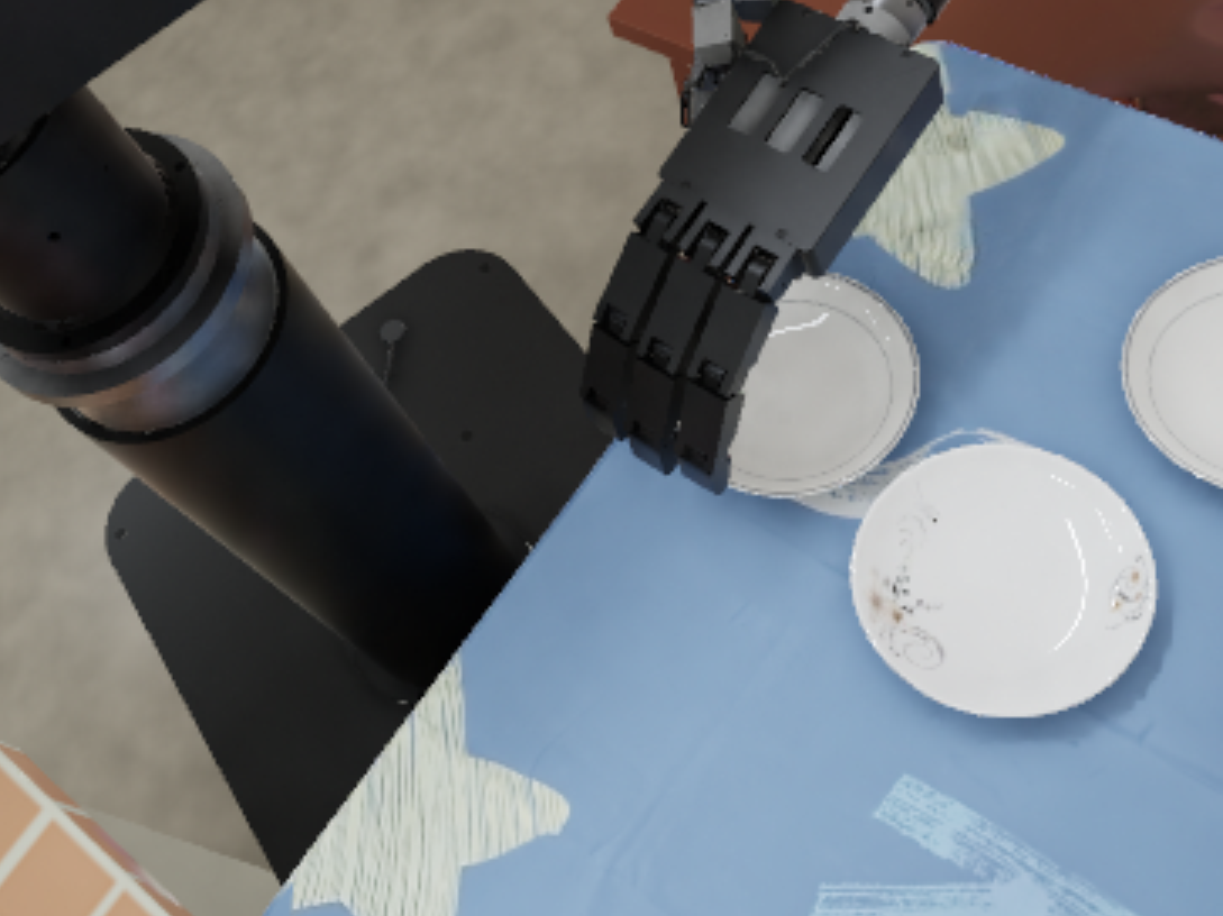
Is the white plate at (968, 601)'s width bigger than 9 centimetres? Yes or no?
Yes
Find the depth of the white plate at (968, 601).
86.0 centimetres
